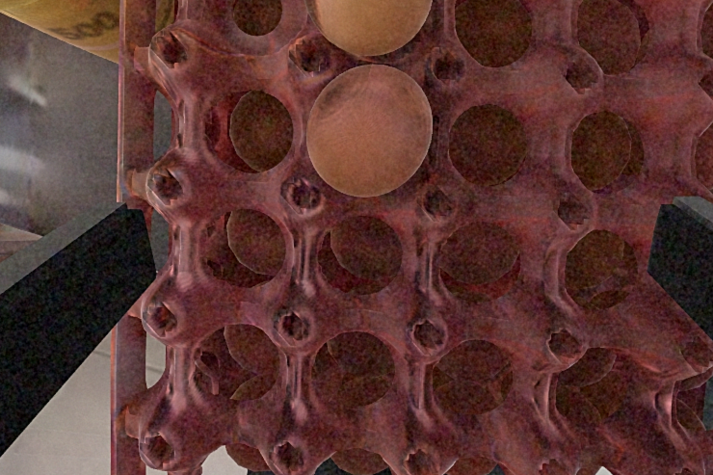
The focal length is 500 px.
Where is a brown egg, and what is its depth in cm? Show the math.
Position in the image: (356, 142)
Opposite edges: (369, 64), (369, 196)
Span in pixels = 196 - 64 = 132 px
Real span ≈ 4.2 cm
Depth = focal length · real span / span in pixels = 500 · 4.2 / 132 = 15.9 cm
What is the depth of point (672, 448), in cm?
18.4
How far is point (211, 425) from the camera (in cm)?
19.2
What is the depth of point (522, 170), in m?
0.20
